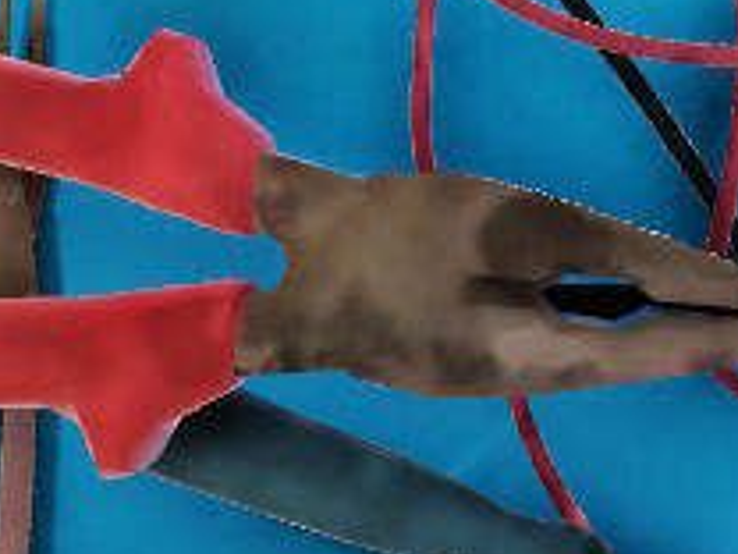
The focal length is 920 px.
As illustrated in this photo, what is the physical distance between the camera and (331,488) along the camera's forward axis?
139mm

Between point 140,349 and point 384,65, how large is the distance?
5.4 cm

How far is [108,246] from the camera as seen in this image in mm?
149

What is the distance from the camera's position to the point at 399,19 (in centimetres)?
13.7

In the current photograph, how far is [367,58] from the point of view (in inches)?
5.46

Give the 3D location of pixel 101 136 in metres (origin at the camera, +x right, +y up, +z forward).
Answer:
(-0.034, 0.018, 0.119)

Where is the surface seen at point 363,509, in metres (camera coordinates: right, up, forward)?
(0.000, -0.032, 0.139)

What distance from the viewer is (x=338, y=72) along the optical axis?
0.458 feet

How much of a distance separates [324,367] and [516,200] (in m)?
0.032

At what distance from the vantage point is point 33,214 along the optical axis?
0.480 feet

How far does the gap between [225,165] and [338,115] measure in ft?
0.096

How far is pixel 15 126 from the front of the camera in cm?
12.2

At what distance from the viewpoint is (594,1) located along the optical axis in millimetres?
133

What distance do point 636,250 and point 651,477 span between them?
0.165ft
